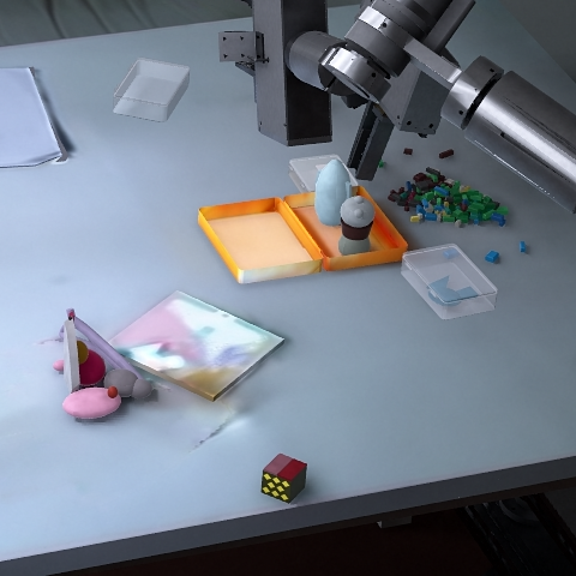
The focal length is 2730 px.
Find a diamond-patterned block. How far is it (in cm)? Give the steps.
Location: (275, 479)
Edge pixels: (276, 498), (291, 458)
Size in the image = √((291 − 276)² + (498 − 458)²) = 43 px
True size ≈ 3.9 cm
Distance from the camera = focal length × true size ÷ size in the image = 2730 × 3.9 ÷ 43 = 247.6 cm
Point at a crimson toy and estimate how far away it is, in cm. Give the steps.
Location: (87, 360)
Edge pixels: (63, 322), (90, 385)
Size in the image = √((90 − 63)² + (385 − 322)²) = 69 px
True size ≈ 6.7 cm
Distance from the camera = focal length × true size ÷ size in the image = 2730 × 6.7 ÷ 69 = 265.1 cm
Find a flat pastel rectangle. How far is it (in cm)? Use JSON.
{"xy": [189, 343], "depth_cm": 264.4}
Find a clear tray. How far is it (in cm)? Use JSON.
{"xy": [444, 264], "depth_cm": 276.9}
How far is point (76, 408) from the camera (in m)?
2.52
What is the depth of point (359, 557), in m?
3.60
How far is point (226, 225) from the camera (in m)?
2.85
